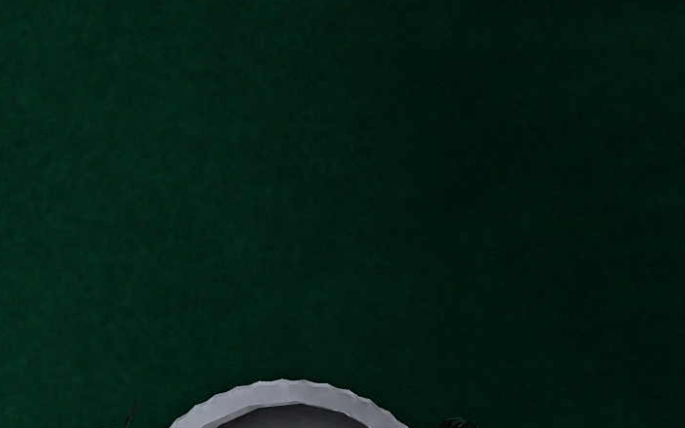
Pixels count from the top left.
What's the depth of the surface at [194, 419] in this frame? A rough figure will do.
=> 10 cm.
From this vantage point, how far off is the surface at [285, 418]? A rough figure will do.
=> 12 cm.
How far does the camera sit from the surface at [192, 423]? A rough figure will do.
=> 10 cm.
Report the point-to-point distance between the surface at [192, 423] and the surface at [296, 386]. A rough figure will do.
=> 1 cm.
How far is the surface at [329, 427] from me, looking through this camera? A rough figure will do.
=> 12 cm.
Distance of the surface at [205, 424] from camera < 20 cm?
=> Yes.
